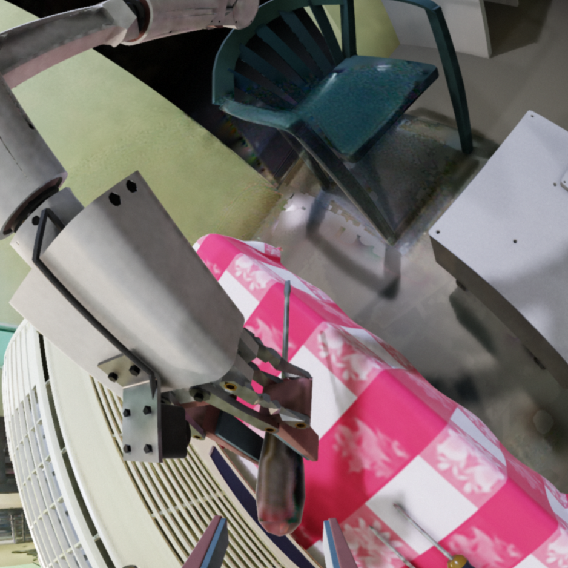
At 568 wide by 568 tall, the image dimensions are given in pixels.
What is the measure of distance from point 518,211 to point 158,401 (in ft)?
2.639

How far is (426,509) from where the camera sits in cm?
23.7

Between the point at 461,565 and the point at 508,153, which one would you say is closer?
the point at 461,565

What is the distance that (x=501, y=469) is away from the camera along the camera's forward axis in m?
0.220

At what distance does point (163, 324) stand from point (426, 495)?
32.3 cm

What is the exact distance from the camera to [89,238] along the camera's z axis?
7.7 cm

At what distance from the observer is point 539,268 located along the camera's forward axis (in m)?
0.512

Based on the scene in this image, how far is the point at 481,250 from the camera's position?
0.602 m

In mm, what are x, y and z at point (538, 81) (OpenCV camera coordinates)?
(1254, -1084, 904)

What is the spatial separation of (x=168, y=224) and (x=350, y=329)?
36.8cm

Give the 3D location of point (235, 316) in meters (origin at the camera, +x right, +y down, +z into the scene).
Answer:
(-0.021, 0.014, 0.130)

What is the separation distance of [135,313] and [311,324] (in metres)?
0.305

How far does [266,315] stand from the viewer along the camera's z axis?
0.425 meters

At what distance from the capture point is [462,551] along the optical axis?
0.636ft

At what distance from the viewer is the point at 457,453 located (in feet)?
0.798

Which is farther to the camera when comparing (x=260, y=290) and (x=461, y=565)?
(x=260, y=290)

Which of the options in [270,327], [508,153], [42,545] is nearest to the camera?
[42,545]

